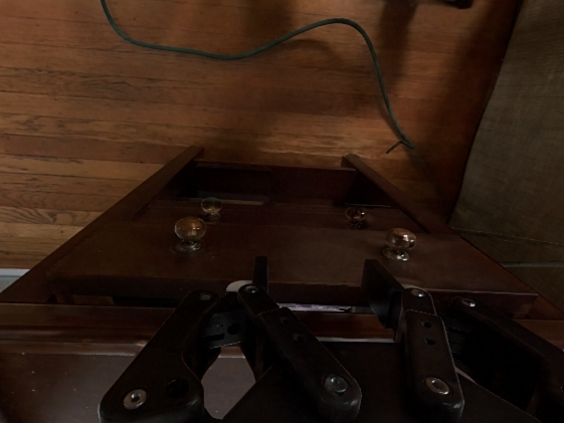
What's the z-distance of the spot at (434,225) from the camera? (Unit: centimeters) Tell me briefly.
Along the camera's viewing axis, the spot at (434,225) is 39.9 centimeters out.

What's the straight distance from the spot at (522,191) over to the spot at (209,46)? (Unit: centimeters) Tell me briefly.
Measured point to point, the spot at (522,191) and the spot at (209,46) are 75.7 centimeters apart.

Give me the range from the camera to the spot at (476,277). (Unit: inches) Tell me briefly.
In camera coordinates, the spot at (476,277) has a depth of 9.5 inches.

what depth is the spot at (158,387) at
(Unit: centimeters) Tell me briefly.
The spot at (158,387) appears at a camera distance of 6.8 centimeters.

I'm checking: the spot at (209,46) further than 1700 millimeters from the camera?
Nope

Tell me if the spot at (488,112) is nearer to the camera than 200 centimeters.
Yep

